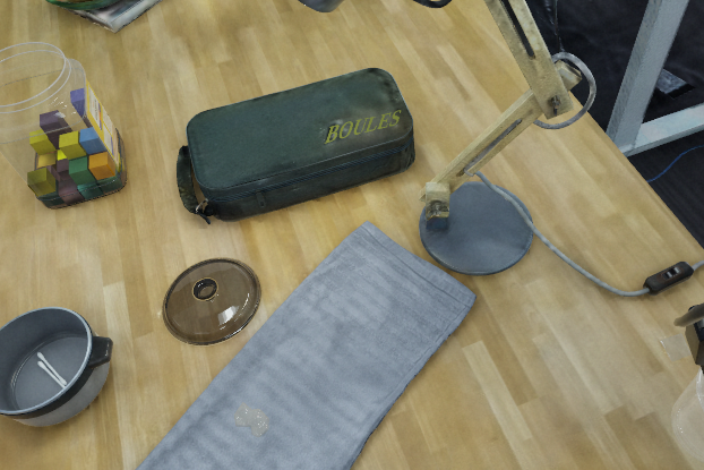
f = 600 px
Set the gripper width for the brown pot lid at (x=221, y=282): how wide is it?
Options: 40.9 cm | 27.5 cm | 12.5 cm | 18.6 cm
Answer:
12.5 cm
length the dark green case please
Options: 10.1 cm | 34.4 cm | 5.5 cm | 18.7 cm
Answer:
34.4 cm
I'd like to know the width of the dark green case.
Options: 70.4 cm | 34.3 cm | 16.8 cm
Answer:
16.8 cm
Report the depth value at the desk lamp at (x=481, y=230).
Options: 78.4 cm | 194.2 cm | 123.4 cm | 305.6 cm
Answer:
78.4 cm
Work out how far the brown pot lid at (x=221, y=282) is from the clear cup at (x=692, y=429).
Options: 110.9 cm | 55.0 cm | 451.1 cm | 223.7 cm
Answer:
55.0 cm
